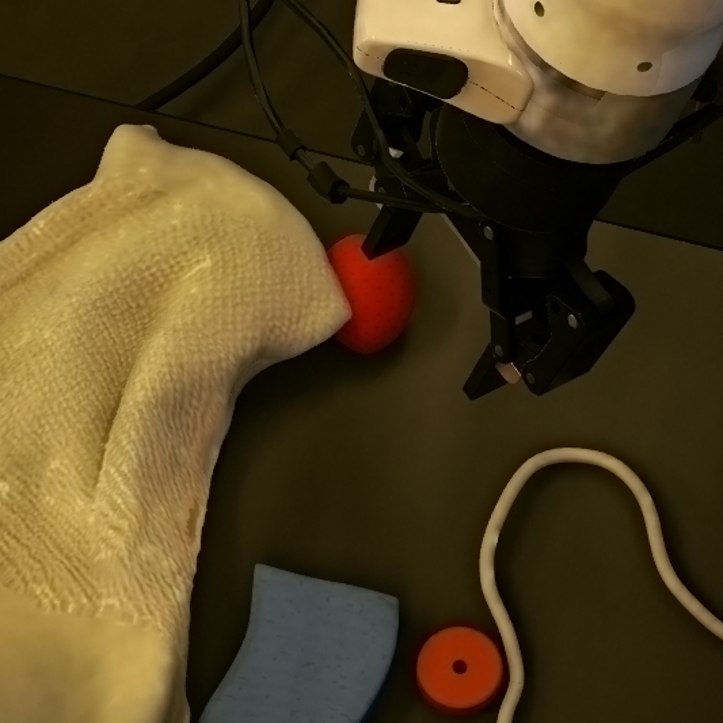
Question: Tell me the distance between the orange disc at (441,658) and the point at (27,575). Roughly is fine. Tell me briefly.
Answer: 0.2 metres

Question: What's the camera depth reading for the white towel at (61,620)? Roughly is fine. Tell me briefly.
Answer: Around 1.7 metres.

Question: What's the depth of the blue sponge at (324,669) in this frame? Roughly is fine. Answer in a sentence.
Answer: The blue sponge at (324,669) sits about 1.7 metres away.

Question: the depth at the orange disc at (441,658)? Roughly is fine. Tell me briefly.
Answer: Roughly 1.7 metres from the viewpoint.

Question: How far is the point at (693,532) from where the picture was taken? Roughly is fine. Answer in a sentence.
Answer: It's about 1.7 metres away.

